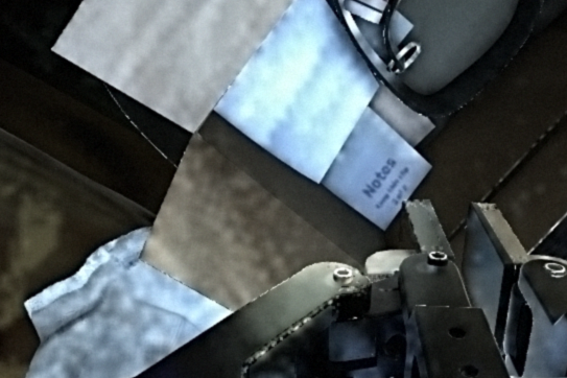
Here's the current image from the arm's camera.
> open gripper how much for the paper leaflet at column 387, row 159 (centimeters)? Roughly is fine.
Roughly 8cm.
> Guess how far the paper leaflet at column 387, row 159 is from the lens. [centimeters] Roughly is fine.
Roughly 58cm.
